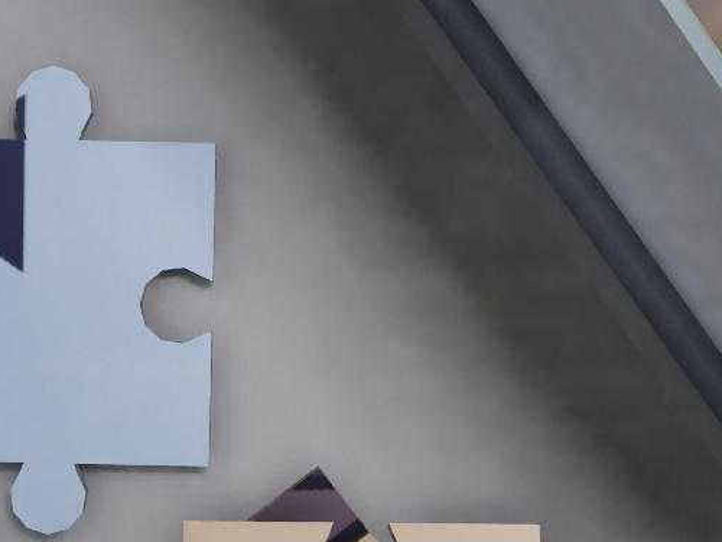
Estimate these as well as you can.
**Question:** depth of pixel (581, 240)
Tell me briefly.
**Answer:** Pixel (581, 240) sits about 14.3 cm away.

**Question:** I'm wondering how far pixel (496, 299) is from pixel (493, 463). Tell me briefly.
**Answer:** That's roughly 1.6 cm.

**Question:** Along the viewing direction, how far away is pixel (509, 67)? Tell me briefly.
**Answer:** The camera is 14.6 cm from pixel (509, 67).

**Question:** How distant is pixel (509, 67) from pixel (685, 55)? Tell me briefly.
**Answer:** My estimate is 4.9 cm.

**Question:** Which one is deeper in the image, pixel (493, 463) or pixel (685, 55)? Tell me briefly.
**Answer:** Pixel (493, 463) is deeper.

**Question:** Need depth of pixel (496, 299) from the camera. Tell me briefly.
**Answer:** That's 14.0 cm.

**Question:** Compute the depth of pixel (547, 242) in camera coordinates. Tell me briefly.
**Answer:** About 14.0 cm.

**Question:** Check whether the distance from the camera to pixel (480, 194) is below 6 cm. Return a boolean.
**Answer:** False

